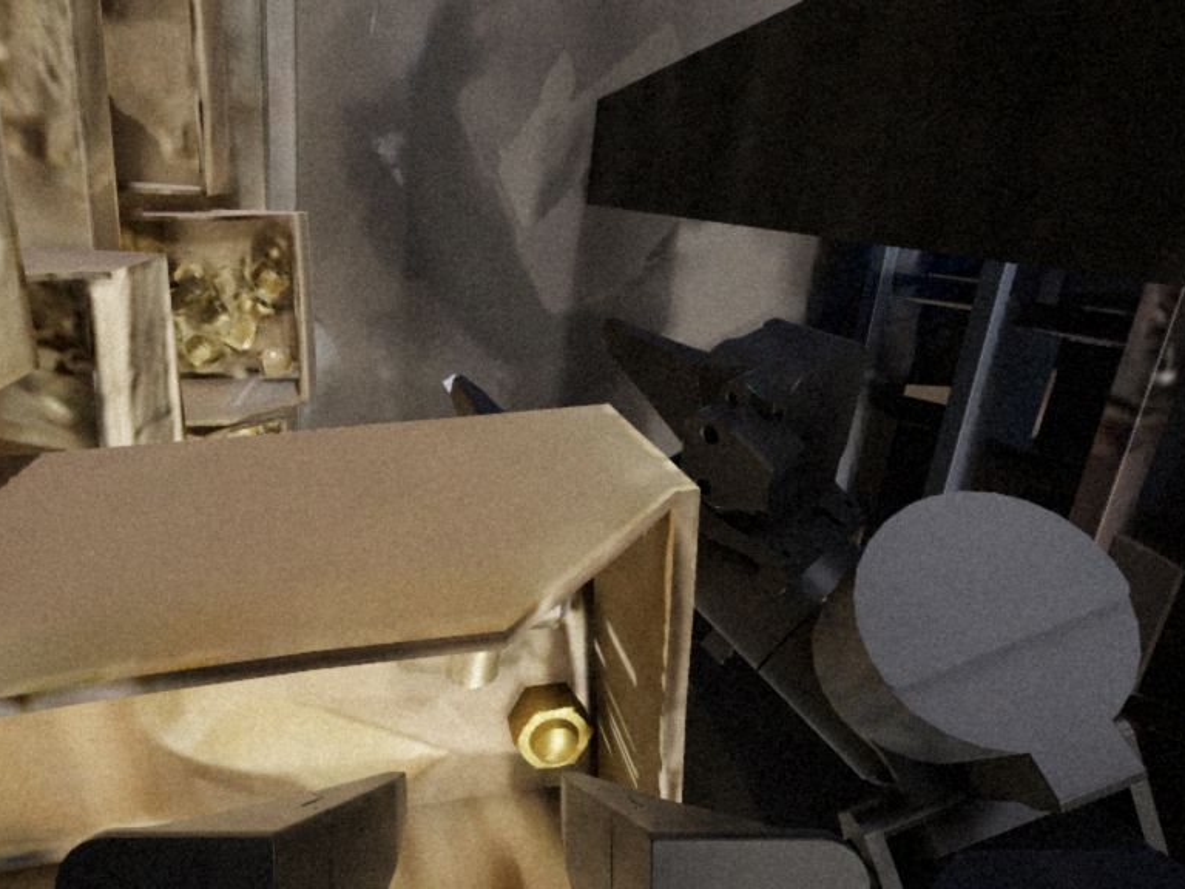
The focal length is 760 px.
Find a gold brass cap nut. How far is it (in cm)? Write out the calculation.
Location: (534, 718)
Edges: (510, 732), (589, 717)
Apparent size = √((589 - 510)² + (732 - 717)²) = 80 px
Real size ≈ 2.3 cm
Depth = focal length × real size / apparent size = 760 × 2.3 / 80 = 21.8 cm
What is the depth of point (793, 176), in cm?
48.5
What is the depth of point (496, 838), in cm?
22.4
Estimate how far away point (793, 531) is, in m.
0.256
